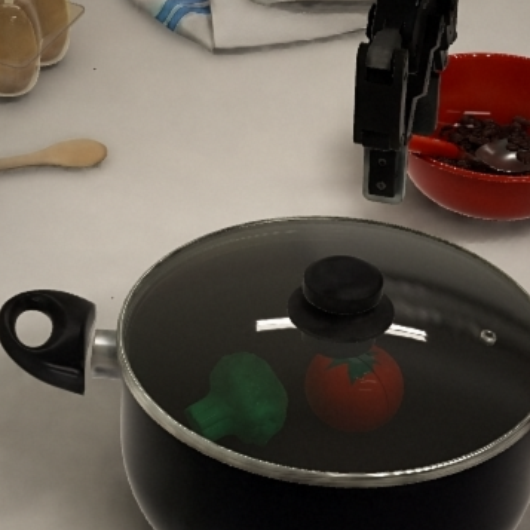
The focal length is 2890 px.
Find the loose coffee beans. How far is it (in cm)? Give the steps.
Location: (493, 131)
Edge pixels: (457, 129), (502, 139)
Span in pixels = √((502 - 457)² + (139 - 129)²) = 46 px
Actual span ≈ 3.2 cm
Distance from the camera = focal length · actual span / span in pixels = 2890 · 3.2 / 46 = 201.0 cm
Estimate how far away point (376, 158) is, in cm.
149.5
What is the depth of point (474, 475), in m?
1.548
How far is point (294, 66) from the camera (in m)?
2.076
